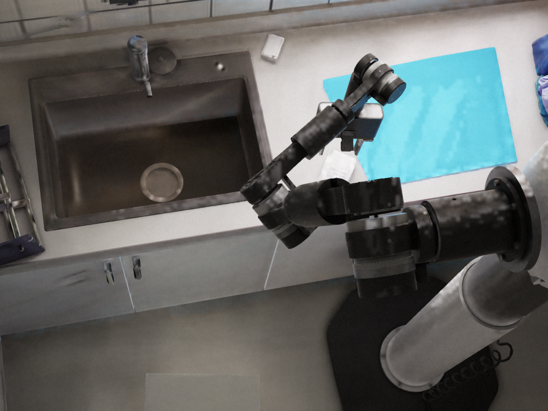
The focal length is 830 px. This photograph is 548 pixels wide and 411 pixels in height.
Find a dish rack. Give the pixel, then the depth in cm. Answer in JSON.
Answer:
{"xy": [22, 247], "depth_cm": 182.8}

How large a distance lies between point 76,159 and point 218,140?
37.4 cm

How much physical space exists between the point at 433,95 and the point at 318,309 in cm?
88.5

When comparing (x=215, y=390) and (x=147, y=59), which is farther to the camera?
(x=215, y=390)

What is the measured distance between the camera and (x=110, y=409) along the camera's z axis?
8.279ft

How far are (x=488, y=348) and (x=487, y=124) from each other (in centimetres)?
88.8

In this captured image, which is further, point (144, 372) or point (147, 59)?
point (144, 372)

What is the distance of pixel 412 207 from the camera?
131.7cm

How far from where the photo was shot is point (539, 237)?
127.6cm

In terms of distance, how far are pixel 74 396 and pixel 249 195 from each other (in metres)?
1.203

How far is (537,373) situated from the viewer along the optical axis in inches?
105.66

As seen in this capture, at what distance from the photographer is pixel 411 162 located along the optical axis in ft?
6.698

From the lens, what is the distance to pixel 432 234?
1.287 m

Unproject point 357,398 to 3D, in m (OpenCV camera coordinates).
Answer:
(0.258, 0.599, 2.575)

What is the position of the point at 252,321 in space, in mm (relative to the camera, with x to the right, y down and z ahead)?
(-68, 372, 2662)

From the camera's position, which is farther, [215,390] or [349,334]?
[349,334]

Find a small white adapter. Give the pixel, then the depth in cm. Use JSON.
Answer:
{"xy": [276, 46], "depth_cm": 211.1}

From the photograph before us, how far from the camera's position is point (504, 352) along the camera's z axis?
106.25 inches

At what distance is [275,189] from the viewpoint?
1.672m
